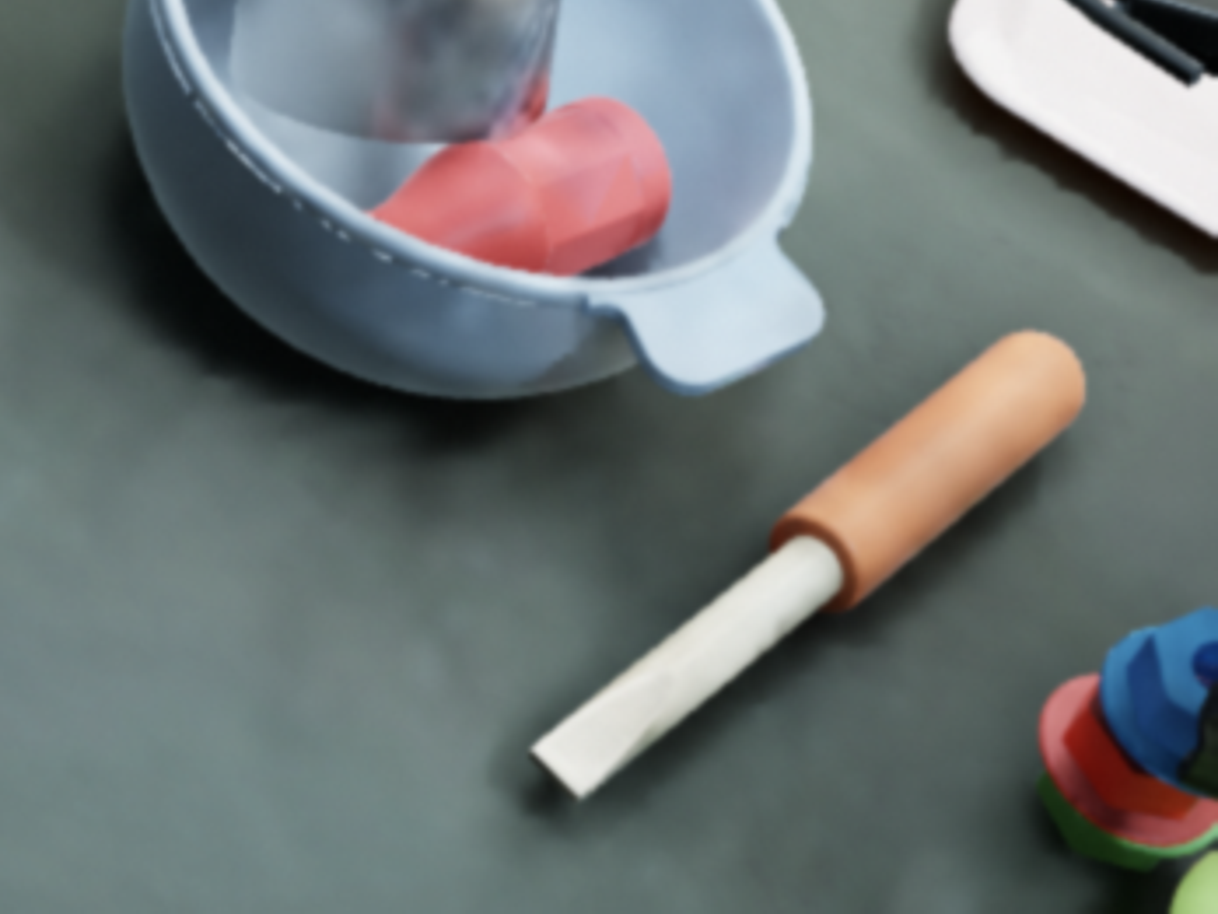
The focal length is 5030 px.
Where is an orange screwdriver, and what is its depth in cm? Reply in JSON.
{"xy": [894, 499], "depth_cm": 87.6}
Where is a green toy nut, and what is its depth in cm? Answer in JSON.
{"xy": [1062, 814], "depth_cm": 86.3}
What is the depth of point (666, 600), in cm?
87.3
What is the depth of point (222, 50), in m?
0.910
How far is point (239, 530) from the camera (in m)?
0.853
